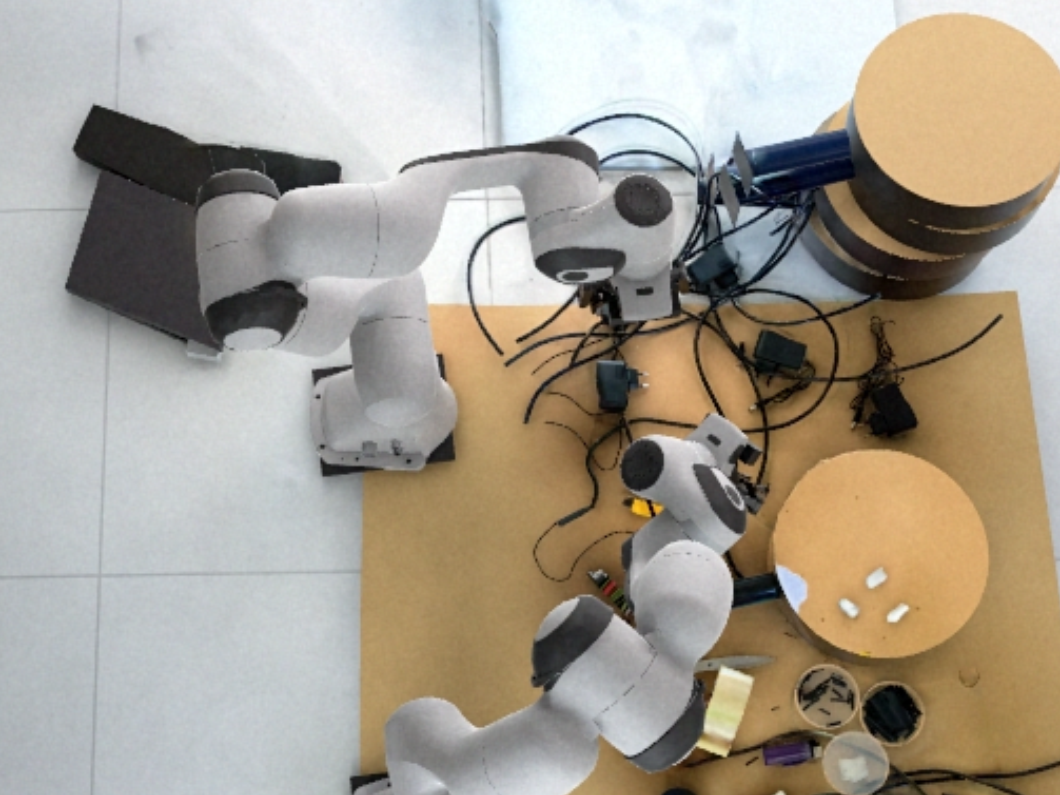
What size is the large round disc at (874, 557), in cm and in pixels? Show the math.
True size ≈ 30.5 cm
Endpoints: (779, 510), (976, 607)
Size in the image = √((976 - 779)² + (607 - 510)²) = 220 px
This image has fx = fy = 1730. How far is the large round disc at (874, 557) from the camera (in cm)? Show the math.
Distance from the camera = focal length × true size / size in the image = 1730 × 30.5 / 220 = 239.8 cm
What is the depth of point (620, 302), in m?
2.155
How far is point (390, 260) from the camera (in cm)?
198.0
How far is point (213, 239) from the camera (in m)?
1.995
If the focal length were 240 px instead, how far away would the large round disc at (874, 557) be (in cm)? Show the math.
Distance from the camera = focal length × true size / size in the image = 240 × 30.5 / 220 = 33.3 cm
